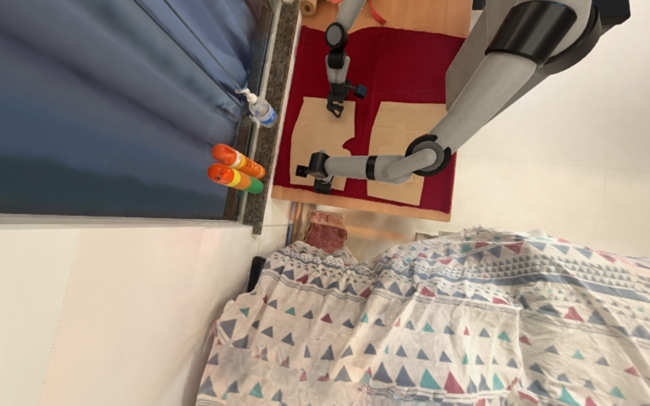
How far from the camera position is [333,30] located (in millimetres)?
607

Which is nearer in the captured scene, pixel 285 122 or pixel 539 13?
pixel 539 13

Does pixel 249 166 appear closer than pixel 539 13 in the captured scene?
No

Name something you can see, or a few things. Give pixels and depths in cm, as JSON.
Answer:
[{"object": "multicoloured spray can", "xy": [244, 183], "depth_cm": 65.8}, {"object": "clear pump bottle", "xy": [256, 107], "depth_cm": 68.9}]

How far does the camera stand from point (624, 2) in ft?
1.35

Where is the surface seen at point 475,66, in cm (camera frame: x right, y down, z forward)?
(41.2, -37.5, 55.0)

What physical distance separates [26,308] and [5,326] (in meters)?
0.02

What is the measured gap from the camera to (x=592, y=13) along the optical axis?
1.024 ft

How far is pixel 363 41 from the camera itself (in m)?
0.90

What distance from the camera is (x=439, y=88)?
82.6 cm

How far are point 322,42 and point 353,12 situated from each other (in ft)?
1.33

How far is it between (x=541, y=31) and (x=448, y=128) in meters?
0.16

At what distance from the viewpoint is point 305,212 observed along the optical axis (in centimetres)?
140.1

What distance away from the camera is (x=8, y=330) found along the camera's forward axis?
0.782 ft

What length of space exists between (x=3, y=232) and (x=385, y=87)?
1033 mm

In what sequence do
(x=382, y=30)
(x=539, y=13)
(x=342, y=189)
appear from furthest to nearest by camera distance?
1. (x=382, y=30)
2. (x=342, y=189)
3. (x=539, y=13)

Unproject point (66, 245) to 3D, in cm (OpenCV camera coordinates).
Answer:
(-35.7, 5.9, 27.7)

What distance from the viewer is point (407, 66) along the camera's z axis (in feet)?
2.81
